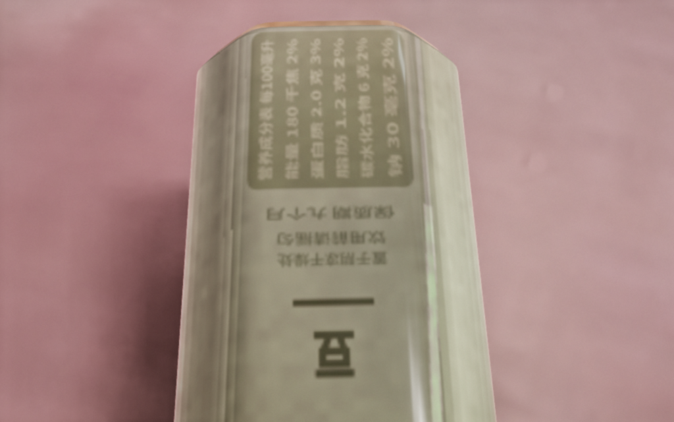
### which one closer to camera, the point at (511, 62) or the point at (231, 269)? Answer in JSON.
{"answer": "point at (231, 269)"}

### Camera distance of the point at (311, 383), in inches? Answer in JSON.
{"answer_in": 4.9}

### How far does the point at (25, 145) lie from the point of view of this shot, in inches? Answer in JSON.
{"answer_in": 8.9}

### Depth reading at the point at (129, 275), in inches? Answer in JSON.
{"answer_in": 8.2}

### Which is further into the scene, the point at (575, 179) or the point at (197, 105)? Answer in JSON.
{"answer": "point at (575, 179)"}

